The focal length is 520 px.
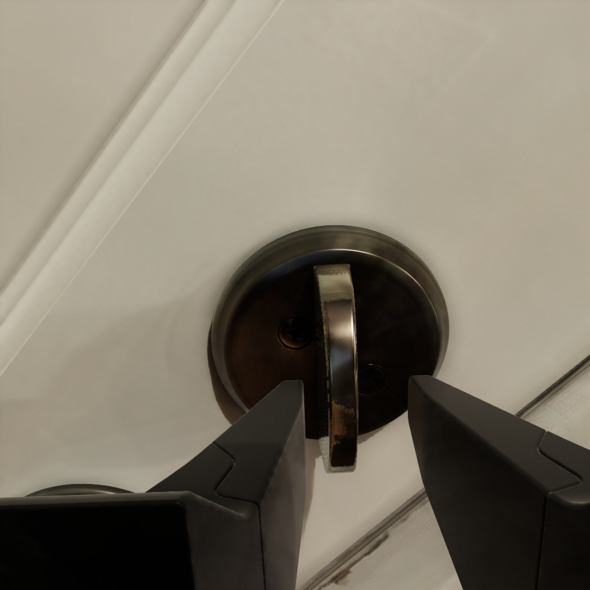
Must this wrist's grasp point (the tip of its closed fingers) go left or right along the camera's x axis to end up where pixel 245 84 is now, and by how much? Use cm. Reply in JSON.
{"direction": "left", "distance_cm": 2.4}

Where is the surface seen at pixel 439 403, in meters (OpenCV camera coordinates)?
(0.024, 0.018, 0.088)

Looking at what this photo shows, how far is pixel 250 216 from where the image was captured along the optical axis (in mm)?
127

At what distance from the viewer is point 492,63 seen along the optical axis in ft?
0.377

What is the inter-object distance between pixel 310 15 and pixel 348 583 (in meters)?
0.169

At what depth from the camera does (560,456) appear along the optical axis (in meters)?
0.065

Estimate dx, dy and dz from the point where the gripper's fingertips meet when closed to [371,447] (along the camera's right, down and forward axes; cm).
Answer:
(1.0, 2.4, 4.9)

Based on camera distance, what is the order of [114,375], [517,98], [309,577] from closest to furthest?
[517,98]
[114,375]
[309,577]

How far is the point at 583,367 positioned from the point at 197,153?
12.1 cm

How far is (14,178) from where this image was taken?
0.452 feet

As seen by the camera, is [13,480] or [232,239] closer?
[232,239]

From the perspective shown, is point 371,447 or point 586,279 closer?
point 586,279

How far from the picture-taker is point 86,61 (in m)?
0.127

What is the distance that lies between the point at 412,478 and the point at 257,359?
0.227 feet

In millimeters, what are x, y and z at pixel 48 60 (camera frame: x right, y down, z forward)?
(-59, -56, 126)

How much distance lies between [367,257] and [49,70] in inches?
3.52

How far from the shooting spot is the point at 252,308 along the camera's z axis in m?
0.128

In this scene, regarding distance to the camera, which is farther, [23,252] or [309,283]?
[23,252]

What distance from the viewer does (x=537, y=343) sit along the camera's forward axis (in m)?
0.145

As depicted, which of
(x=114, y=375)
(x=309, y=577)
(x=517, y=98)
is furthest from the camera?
(x=309, y=577)

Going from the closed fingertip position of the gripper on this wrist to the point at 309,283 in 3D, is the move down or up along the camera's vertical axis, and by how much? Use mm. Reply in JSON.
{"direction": "up", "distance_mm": 25}

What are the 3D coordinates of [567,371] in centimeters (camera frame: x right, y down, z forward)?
(7.7, 2.2, 14.9)

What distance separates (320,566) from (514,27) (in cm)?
16.9

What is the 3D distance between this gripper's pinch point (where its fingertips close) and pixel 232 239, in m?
0.050

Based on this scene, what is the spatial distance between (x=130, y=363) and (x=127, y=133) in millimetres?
60

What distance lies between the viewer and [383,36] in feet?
0.367

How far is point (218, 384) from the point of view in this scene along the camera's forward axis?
0.147 meters
